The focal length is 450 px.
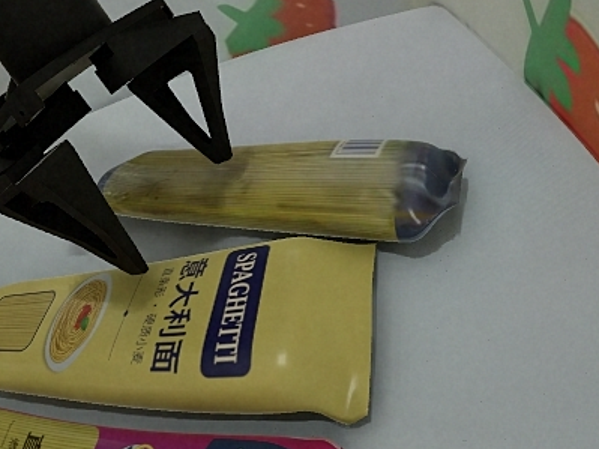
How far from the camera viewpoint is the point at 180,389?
0.573 feet

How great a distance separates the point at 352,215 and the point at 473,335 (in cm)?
8.5

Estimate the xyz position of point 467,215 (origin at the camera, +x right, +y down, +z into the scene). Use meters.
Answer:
(0.092, -0.005, 0.231)

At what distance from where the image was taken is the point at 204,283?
0.210 metres

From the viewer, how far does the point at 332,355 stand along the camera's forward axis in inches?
6.84

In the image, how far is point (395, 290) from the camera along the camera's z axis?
21.0 cm

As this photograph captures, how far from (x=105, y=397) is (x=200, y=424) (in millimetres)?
47

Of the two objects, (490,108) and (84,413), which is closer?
(84,413)

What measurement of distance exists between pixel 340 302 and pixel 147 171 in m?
0.207

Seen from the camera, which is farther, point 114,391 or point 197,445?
point 114,391

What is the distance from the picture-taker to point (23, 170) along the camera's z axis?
0.155 metres

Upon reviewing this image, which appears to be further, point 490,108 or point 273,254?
point 490,108

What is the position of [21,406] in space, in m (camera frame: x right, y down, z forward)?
(-0.169, 0.112, 0.220)

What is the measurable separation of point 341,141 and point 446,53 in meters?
0.209

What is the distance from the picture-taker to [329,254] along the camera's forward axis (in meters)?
0.213

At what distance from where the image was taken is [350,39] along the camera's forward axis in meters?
0.498

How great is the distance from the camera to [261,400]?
0.166m
